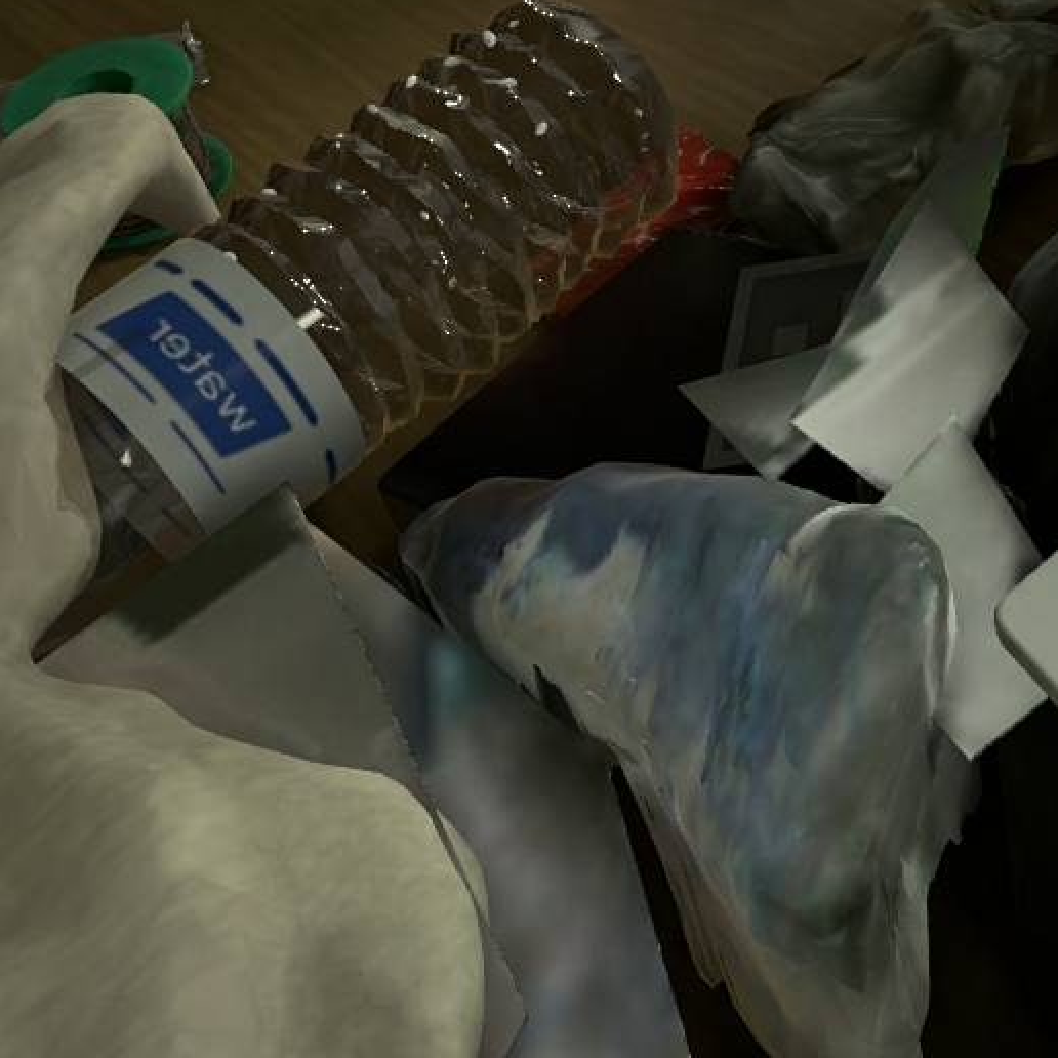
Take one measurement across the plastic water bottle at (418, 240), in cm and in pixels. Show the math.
Real size ~ 15.4 cm
Edge pixels: (57, 504), (653, 70)
Apparent size = sqrt((653 - 57)**2 + (504 - 70)**2) = 737 px
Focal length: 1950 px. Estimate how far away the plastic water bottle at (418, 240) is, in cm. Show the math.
Distance from the camera = focal length * real size / apparent size = 1950 * 15.4 / 737 = 40.7 cm
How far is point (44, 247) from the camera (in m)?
0.371
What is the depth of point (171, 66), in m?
0.490
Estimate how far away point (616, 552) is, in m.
0.294
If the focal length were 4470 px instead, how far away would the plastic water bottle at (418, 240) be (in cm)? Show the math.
Distance from the camera = focal length * real size / apparent size = 4470 * 15.4 / 737 = 93.4 cm
